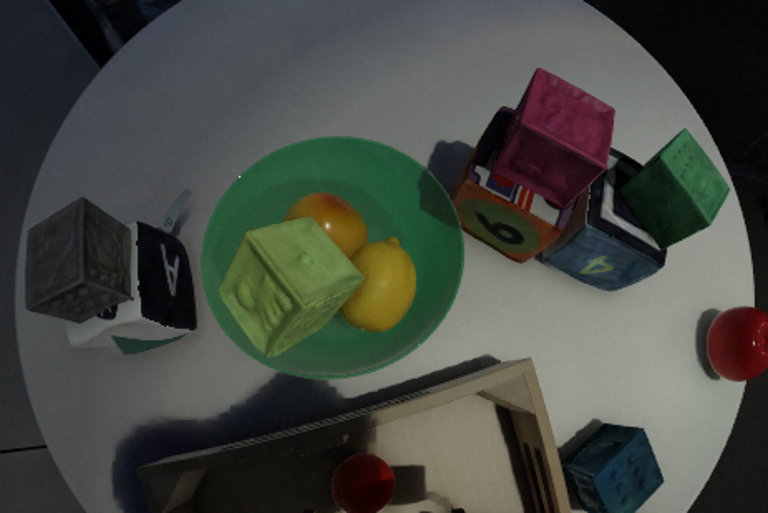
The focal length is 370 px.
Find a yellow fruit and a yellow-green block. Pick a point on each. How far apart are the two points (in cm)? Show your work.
Yellow fruit: pixel (387, 263), depth: about 22.9 cm
Yellow-green block: pixel (287, 302), depth: about 18.5 cm
Offset across the image: about 5.8 cm
Depth offset = 22.9 - 18.5 = 4.4 cm
Straight-line distance = sqrt(offset across the image^2 + depth offset^2) = sqrt(5.8^2 + 4.4^2) = 7.3 cm
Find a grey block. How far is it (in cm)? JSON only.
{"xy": [67, 273], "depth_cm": 15.7}
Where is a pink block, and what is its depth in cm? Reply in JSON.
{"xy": [543, 156], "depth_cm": 18.4}
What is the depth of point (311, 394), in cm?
27.0
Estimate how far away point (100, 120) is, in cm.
32.8
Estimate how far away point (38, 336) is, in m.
0.279
